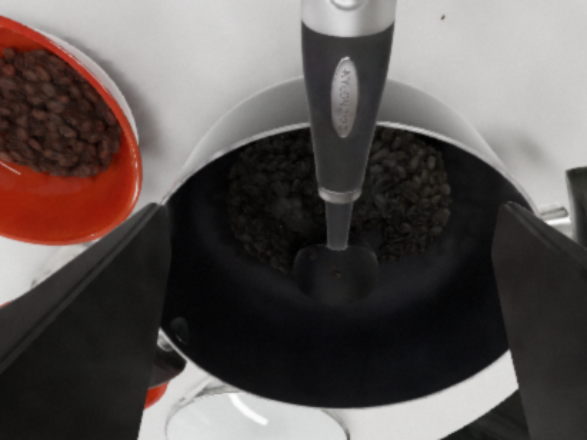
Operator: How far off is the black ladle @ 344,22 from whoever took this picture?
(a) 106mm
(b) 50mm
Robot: a
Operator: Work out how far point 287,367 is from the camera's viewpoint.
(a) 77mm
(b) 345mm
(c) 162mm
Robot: b
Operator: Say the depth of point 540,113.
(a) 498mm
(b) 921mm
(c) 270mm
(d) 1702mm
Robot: c
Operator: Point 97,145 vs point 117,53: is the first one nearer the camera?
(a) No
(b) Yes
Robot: a
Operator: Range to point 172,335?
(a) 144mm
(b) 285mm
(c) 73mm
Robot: b
